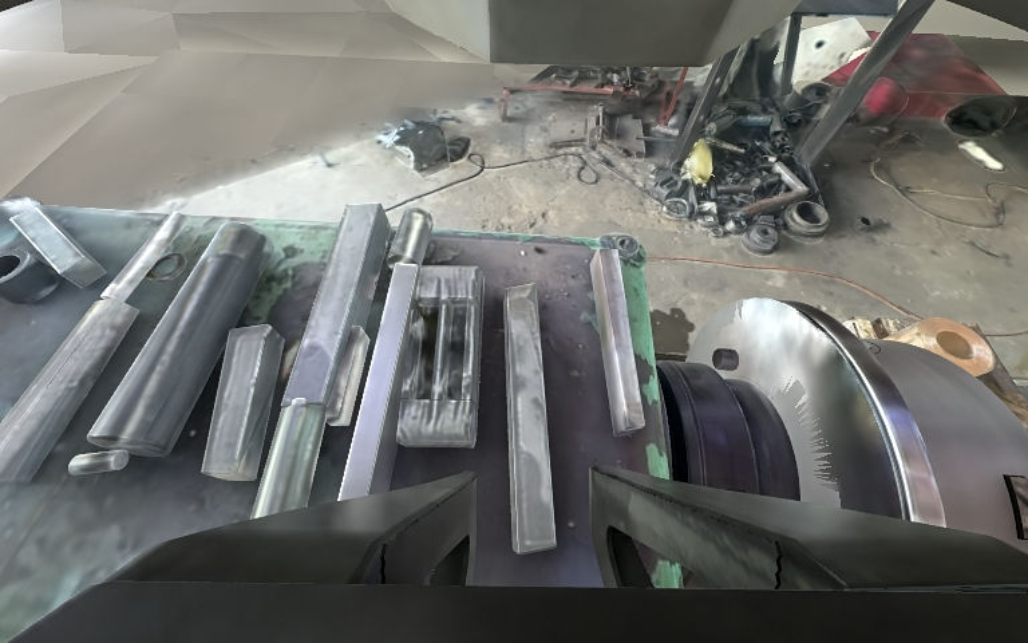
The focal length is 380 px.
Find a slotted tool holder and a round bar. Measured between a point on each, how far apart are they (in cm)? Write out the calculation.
Slotted tool holder: at (447, 410), depth ≈ 12.3 cm
Round bar: at (134, 425), depth ≈ 11.5 cm
Difference in the image plane ≈ 9.3 cm
Depth difference = 12.3 - 11.5 = 0.8 cm
Distance = sqrt(difference in the image plane^2 + depth difference^2) = sqrt(9.3^2 + 0.8^2) = 9.3 cm
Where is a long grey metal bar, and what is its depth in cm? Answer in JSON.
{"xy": [305, 381], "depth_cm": 12.6}
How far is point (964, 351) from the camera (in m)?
0.310
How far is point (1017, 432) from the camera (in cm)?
16.1
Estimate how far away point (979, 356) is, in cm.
30.0
